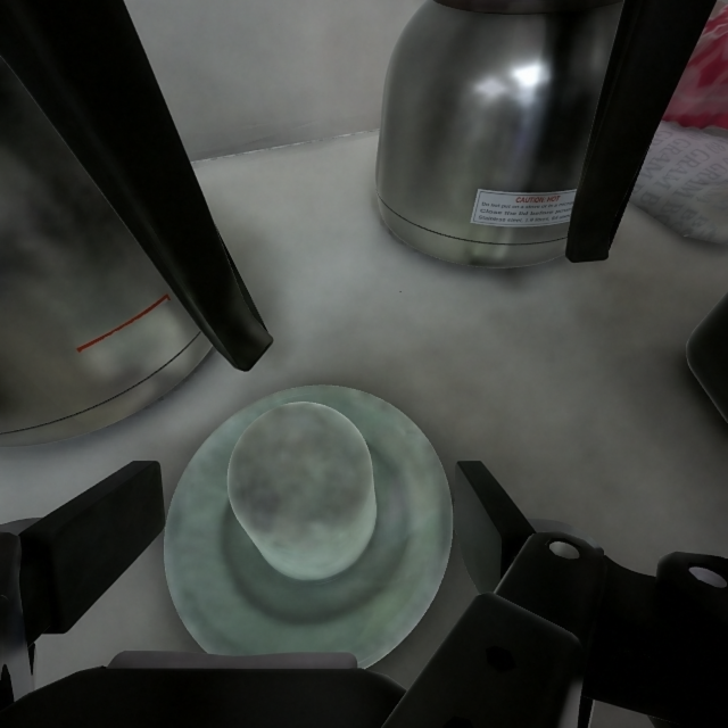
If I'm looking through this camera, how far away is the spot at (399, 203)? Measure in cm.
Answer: approximately 23.7 cm
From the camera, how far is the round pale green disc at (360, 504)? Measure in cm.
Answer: approximately 10.0 cm
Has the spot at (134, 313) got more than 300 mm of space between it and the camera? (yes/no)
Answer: no
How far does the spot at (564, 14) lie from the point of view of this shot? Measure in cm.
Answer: approximately 16.3 cm
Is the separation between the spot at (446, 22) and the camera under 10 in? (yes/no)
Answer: yes
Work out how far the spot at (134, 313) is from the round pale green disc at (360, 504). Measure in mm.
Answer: approximately 115 mm
